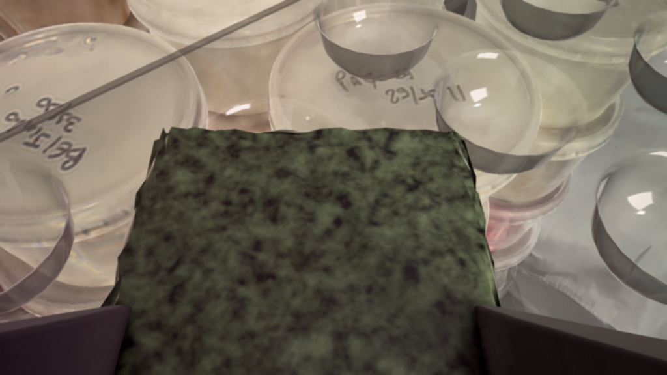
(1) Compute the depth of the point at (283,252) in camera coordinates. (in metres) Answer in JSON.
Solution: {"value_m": 0.083}
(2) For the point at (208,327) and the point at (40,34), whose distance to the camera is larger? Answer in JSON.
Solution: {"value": "point at (40,34)"}
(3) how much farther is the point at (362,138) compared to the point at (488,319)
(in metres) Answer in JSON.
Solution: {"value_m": 0.030}
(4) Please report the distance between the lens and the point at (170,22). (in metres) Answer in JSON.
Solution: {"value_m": 0.265}
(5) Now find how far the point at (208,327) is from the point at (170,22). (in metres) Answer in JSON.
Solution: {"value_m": 0.228}
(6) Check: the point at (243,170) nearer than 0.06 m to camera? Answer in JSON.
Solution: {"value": false}
